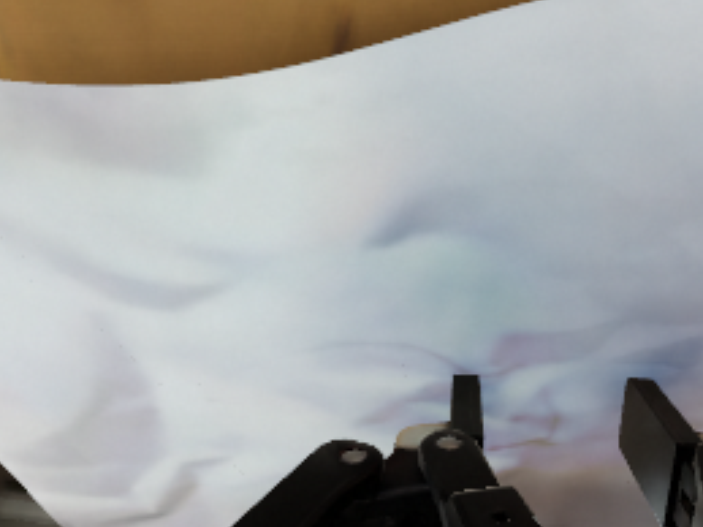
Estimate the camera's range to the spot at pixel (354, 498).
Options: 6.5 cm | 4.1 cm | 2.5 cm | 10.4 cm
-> 10.4 cm
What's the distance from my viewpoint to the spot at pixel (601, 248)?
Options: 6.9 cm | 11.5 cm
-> 11.5 cm
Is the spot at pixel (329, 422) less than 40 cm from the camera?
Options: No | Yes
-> Yes
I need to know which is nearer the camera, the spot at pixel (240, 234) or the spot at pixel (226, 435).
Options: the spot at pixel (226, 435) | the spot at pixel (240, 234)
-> the spot at pixel (240, 234)
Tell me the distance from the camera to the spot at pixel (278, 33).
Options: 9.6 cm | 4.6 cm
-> 9.6 cm
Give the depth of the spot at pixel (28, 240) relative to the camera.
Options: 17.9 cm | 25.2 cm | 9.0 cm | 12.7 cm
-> 12.7 cm
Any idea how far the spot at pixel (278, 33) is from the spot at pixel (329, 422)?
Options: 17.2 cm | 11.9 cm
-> 11.9 cm
